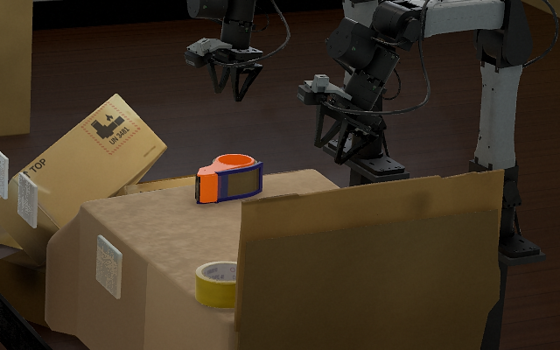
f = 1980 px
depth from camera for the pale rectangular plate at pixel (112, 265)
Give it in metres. 3.58
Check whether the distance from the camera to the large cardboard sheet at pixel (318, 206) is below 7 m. Yes.
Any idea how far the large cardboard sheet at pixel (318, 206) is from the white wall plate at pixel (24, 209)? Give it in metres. 0.91
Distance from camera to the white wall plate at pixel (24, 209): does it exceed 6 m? No.
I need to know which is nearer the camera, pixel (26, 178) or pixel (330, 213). pixel (330, 213)
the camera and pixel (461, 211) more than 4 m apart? No.
